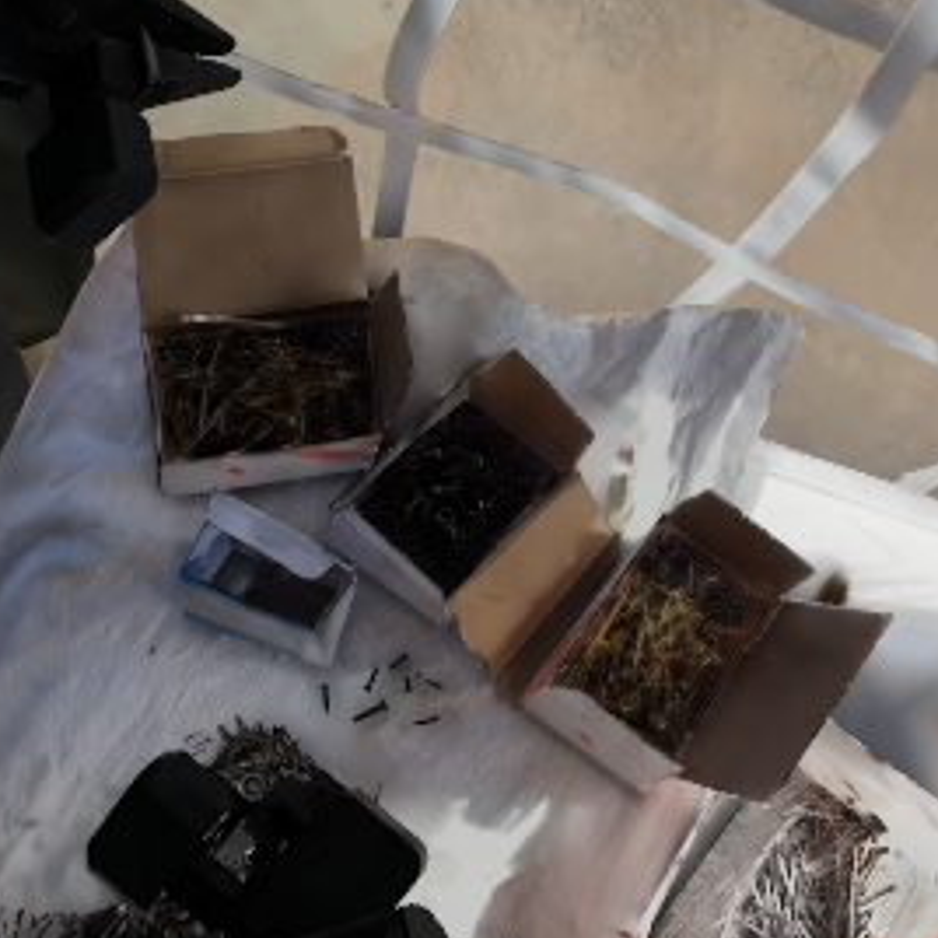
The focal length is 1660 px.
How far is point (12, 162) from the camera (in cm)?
126.1
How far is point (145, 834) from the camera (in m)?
0.682
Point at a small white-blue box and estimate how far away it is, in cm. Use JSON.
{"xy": [267, 596], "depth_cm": 89.2}
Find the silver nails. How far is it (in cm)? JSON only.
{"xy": [799, 862], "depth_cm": 89.0}
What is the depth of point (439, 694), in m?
0.900
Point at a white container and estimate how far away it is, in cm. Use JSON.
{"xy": [918, 915], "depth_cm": 89.7}
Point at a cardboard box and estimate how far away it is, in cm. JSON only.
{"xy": [215, 208], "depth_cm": 87.3}
